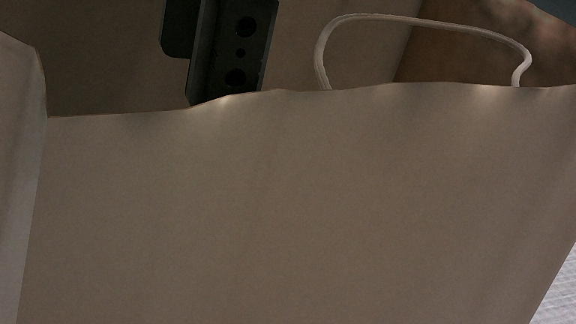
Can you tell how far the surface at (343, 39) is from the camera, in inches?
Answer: Roughly 16.5 inches from the viewpoint.
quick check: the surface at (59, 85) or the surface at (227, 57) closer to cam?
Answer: Should be the surface at (227, 57).
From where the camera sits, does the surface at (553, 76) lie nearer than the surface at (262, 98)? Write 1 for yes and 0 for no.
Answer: 0
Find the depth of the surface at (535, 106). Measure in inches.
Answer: Maybe 11.2 inches.
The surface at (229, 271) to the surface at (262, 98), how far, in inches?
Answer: About 2.4 inches.
